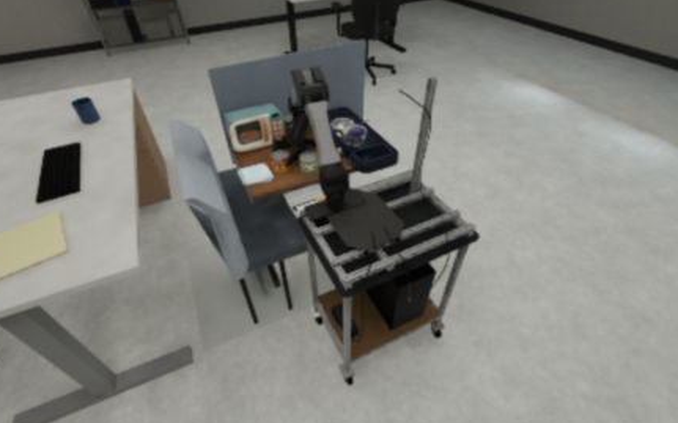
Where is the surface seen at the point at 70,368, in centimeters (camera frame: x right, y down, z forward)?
(-93.3, 54.6, 117.3)

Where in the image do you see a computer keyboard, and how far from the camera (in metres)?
(68, 156), 1.310 metres

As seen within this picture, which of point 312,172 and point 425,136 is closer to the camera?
point 425,136

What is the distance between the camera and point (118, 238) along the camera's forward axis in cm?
101.8

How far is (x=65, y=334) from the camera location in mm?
1122

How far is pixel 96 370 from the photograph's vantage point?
1.249 metres

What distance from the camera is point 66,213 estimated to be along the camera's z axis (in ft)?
3.618

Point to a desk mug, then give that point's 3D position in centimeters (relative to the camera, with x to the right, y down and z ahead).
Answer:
[88,115], at (-112.9, -43.4, 151.1)

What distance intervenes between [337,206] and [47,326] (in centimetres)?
97.1

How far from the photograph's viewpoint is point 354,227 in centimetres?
105.7

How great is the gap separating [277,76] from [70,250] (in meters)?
0.947

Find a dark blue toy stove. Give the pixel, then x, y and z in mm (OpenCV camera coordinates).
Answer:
(367, 154), at (113, -224, 1352)

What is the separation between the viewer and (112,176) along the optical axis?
1.243 m

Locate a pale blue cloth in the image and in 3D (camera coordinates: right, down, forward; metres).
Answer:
(254,170), at (-0.324, -0.157, 1.297)

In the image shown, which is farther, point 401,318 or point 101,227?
point 401,318

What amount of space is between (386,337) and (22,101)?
84.68 inches

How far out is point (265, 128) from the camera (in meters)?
1.351

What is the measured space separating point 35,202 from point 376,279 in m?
1.180

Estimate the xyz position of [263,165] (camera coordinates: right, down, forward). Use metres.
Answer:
(-0.292, -0.177, 1.316)

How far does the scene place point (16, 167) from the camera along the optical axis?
1.296 metres

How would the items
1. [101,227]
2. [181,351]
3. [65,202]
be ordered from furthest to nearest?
[181,351] > [65,202] > [101,227]
